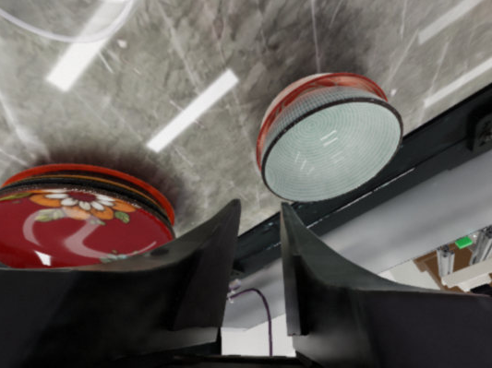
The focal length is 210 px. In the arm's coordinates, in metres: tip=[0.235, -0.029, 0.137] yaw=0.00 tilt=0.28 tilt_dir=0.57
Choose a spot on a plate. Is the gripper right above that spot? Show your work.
Plate: pixel (85, 177)
Spot straight below the gripper: (242, 122)
Offset right in the image ≈ -0.137 m
Offset up in the image ≈ -0.018 m
Image right, in the arm's axes = (cos(yaw), sin(yaw)) = (cos(0.00), sin(0.00)) = (1.000, 0.000)
Image up, in the arm's axes = (-sin(yaw), cos(yaw)) = (0.000, 1.000)
Move = offset right * image right + offset up * image up = -0.137 * (1.000, 0.000) + (-0.018) * (0.000, 1.000) = (-0.137, -0.018) m
Goal = tip + move = (0.235, -0.029) + (-0.137, -0.018) = (0.098, -0.047) m
Distance to move = sqrt((-0.137)^2 + (-0.018)^2) = 0.138 m
Lined up (within 0.02 m)? 0.138 >= 0.02, so no
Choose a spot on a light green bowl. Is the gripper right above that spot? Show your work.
Light green bowl: pixel (346, 128)
Spot straight below the gripper: (242, 122)
Offset right in the image ≈ 0.094 m
Offset up in the image ≈ 0.004 m
Image right, in the arm's axes = (cos(yaw), sin(yaw)) = (cos(0.00), sin(0.00)) = (1.000, 0.000)
Image up, in the arm's axes = (-sin(yaw), cos(yaw)) = (0.000, 1.000)
Move = offset right * image right + offset up * image up = 0.094 * (1.000, 0.000) + 0.004 * (0.000, 1.000) = (0.094, 0.004) m
Goal = tip + move = (0.235, -0.029) + (0.094, 0.004) = (0.329, -0.025) m
Distance to move = sqrt(0.094^2 + 0.004^2) = 0.094 m
Lined up (within 0.02 m)? 0.094 >= 0.02, so no
